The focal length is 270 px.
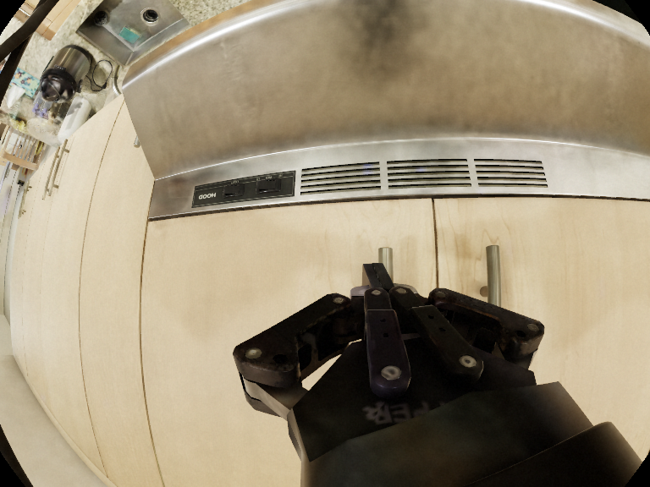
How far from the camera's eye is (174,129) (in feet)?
0.862

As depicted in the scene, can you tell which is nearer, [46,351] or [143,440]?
[143,440]

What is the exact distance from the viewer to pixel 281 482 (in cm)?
22.0

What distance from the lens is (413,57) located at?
0.572 feet

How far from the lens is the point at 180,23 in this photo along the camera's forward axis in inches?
31.98

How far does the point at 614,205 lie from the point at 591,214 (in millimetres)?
48

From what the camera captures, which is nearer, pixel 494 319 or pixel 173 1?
pixel 494 319

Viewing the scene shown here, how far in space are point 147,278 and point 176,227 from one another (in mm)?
91

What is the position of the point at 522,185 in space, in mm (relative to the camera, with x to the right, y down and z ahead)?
(195, -57, 208)

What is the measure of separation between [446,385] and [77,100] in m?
2.056

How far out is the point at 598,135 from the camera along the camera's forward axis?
16.8cm

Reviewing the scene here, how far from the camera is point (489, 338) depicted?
10.2 cm

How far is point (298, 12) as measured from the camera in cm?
15.2

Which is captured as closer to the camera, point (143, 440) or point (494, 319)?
point (494, 319)

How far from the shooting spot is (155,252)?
12.69 inches

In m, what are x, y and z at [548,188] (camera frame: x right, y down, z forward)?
(0.224, -0.056, 0.198)

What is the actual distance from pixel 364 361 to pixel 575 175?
11.72 inches
